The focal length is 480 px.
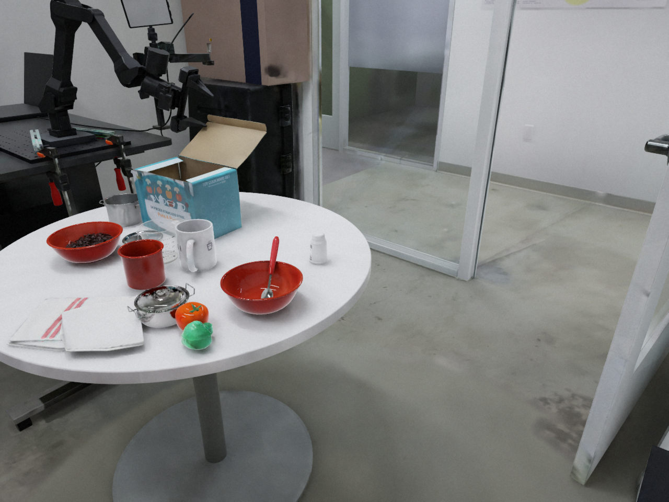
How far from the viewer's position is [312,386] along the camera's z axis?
1808mm

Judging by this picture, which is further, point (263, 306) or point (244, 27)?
point (244, 27)

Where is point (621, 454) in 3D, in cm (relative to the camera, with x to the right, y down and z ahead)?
(91.7, 65.1, 153.0)

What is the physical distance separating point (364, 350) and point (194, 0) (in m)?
2.153

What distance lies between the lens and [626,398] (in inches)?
57.81

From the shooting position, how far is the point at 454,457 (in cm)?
151.8

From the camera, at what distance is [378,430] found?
1.615 meters

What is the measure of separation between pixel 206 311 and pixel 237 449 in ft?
2.693

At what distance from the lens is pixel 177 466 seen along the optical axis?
4.763 ft

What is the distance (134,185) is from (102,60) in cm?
71.4

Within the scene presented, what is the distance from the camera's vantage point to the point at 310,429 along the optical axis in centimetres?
161.7

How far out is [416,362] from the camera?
1.938 metres

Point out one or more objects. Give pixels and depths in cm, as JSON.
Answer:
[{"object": "red mug", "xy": [139, 259], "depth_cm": 97.1}, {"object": "red bowl", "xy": [99, 254], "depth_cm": 109.8}, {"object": "teal box", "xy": [200, 158], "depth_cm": 132.5}, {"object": "white towel", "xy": [82, 330], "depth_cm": 84.6}, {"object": "small steel pot", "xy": [170, 316], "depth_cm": 87.8}]

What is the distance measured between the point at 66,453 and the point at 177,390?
394mm

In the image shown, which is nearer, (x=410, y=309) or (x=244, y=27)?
(x=410, y=309)

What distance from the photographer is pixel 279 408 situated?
1.678 metres

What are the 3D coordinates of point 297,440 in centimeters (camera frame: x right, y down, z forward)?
(-12.1, 61.5, 155.1)

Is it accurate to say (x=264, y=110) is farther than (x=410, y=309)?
Yes
